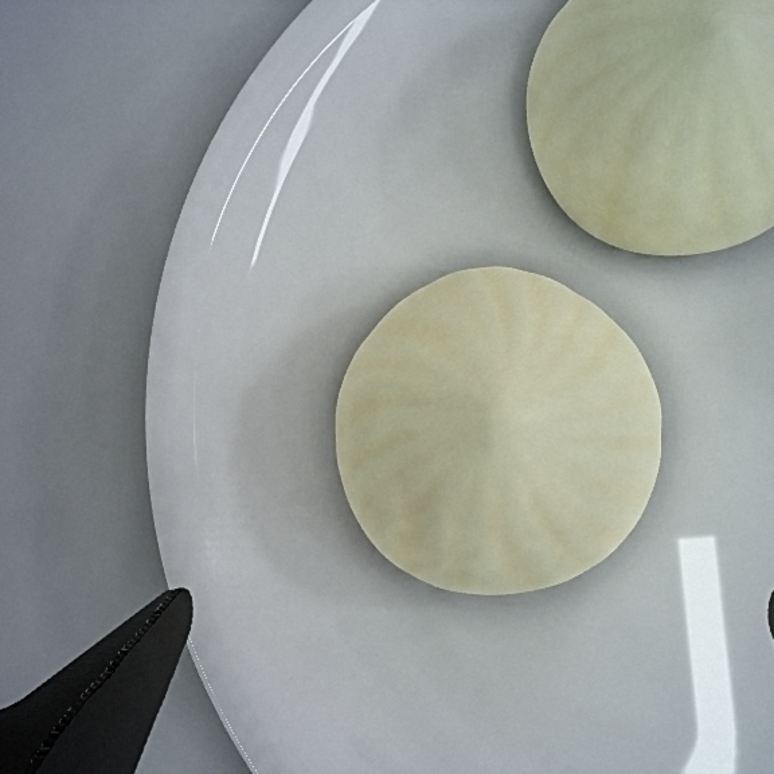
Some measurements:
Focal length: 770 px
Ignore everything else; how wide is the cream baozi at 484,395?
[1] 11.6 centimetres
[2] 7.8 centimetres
[2] 7.8 centimetres
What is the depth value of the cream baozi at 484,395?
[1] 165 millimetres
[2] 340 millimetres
[1] 165 millimetres
